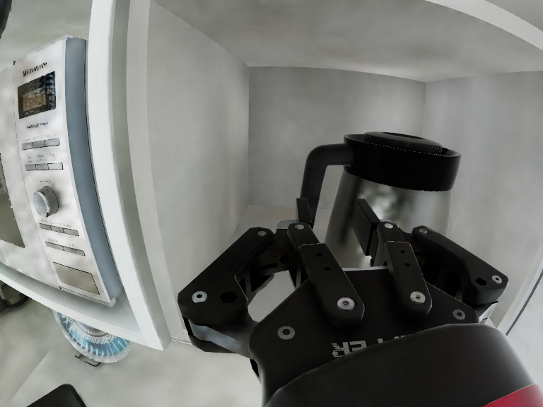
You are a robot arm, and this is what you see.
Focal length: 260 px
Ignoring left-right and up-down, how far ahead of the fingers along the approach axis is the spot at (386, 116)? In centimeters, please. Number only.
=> 33.2
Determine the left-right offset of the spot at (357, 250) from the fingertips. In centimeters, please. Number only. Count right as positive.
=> +4.4
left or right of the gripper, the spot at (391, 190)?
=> right
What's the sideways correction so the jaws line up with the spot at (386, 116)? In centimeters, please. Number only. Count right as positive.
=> +17.2
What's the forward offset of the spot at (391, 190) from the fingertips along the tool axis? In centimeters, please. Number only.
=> 4.9
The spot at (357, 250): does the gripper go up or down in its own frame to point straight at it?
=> down
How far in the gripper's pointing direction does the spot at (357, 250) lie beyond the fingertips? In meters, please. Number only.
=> 0.050
